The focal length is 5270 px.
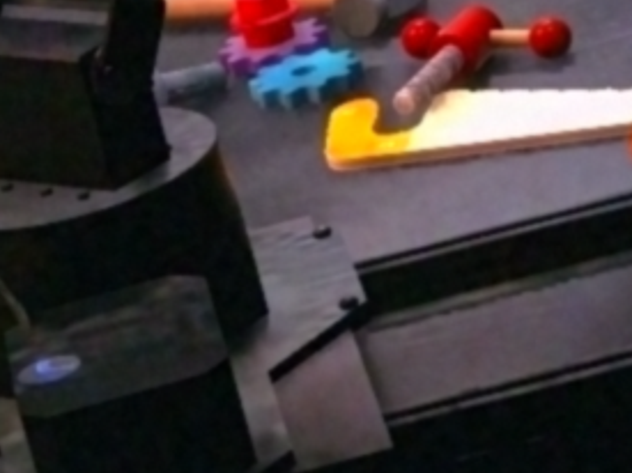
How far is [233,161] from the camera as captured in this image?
2425 mm

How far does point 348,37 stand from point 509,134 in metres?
0.215

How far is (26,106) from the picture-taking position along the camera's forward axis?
2.122m

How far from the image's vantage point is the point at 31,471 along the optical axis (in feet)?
6.739

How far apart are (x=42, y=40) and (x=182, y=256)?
0.104 m

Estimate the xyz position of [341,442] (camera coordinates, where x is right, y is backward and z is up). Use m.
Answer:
(0.010, -2.023, -0.079)

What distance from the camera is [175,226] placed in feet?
6.908

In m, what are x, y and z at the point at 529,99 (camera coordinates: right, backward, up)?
(0.097, -2.388, 0.062)

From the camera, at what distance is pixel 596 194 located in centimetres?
227.9

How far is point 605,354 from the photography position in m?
2.063

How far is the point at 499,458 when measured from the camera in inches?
80.84

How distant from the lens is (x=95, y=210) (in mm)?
2092

